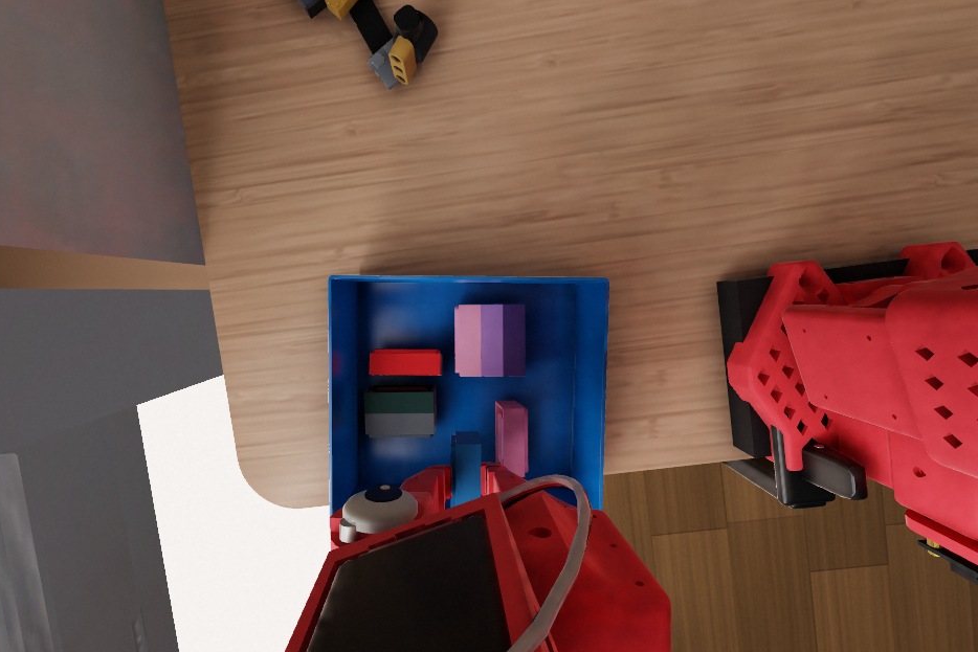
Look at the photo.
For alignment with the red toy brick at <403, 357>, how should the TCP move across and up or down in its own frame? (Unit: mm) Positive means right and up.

(-18, 43)

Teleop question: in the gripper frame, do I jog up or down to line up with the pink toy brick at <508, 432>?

up

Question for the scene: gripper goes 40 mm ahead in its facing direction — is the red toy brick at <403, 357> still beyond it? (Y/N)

N

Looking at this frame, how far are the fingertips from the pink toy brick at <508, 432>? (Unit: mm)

35

